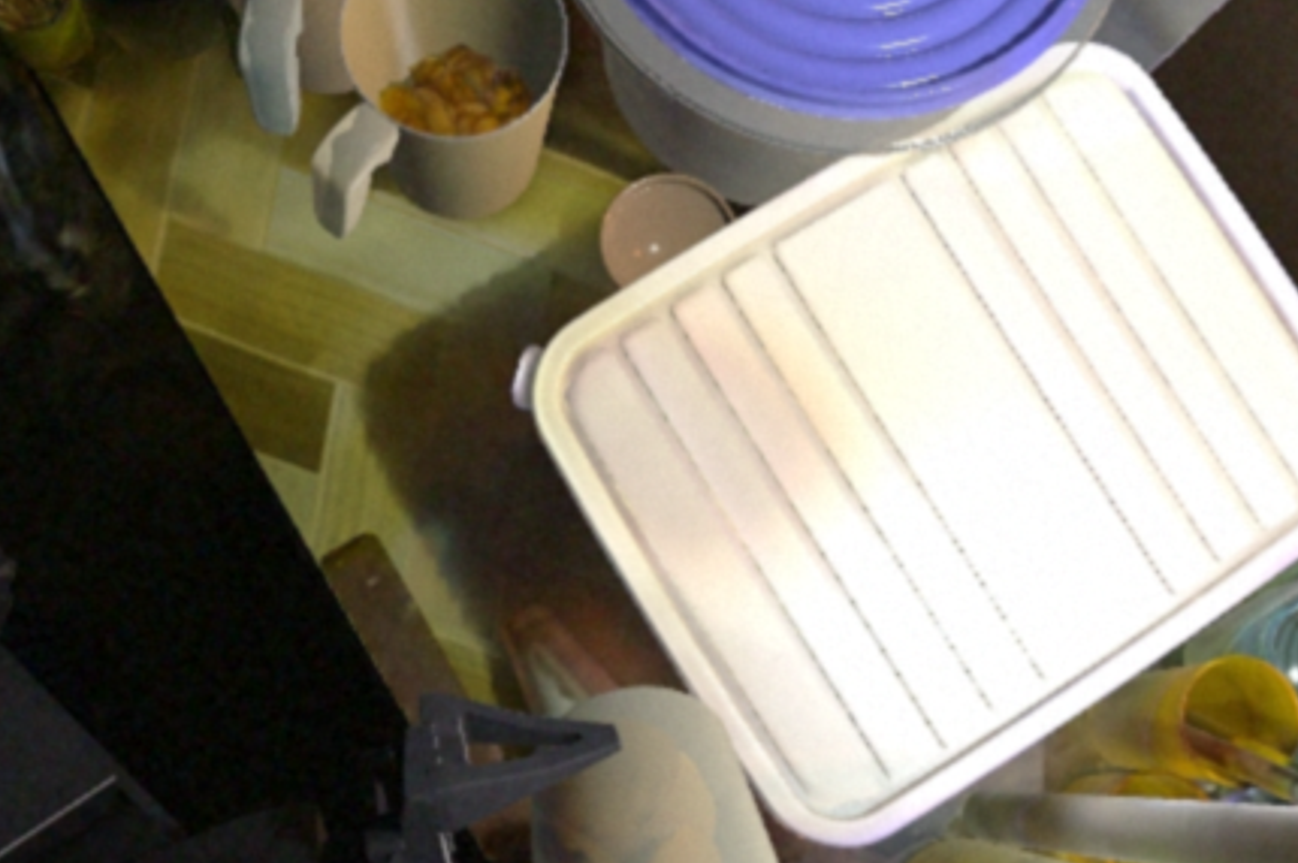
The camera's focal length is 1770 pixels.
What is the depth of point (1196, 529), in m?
0.891
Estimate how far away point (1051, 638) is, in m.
0.867
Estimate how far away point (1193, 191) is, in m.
0.931
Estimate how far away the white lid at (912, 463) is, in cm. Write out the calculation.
Physical size ≈ 37.6 cm
Opposite edges: (649, 628), (1264, 244)
Size in pixels = sqrt((1264 - 649)^2 + (628 - 244)^2) = 725 px
Distance from the camera = focal length * physical size / size in pixels = 1770 * 37.6 / 725 = 91.8 cm
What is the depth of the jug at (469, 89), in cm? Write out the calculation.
Physical size ≈ 10.8 cm
Opposite edges: (344, 65), (552, 105)
Size in pixels = sqrt((552 - 344)^2 + (105 - 65)^2) = 212 px
Distance from the camera = focal length * physical size / size in pixels = 1770 * 10.8 / 212 = 90.2 cm
